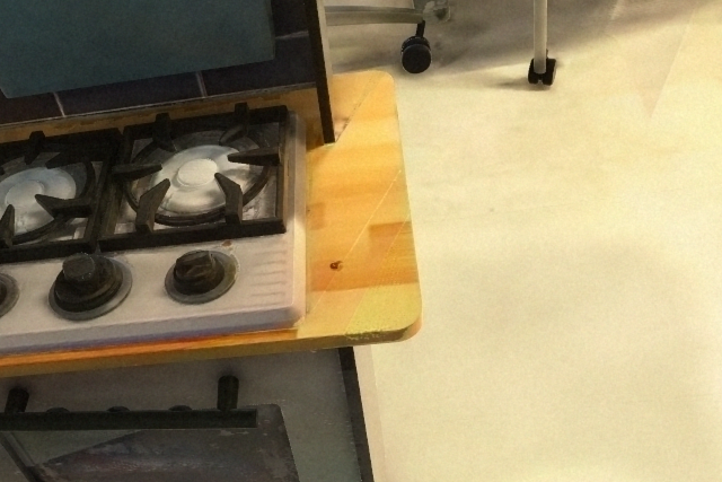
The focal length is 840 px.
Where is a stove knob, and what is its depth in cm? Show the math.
Pixel: (193, 270)
Endpoints: (172, 272), (224, 272)
Span in pixels = 224 − 172 = 52 px
Real span ≈ 3.5 cm
Depth = focal length × real span / span in pixels = 840 × 3.5 / 52 = 56.5 cm
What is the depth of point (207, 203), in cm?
62.0
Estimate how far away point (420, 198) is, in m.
1.455
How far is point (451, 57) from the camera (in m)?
1.714
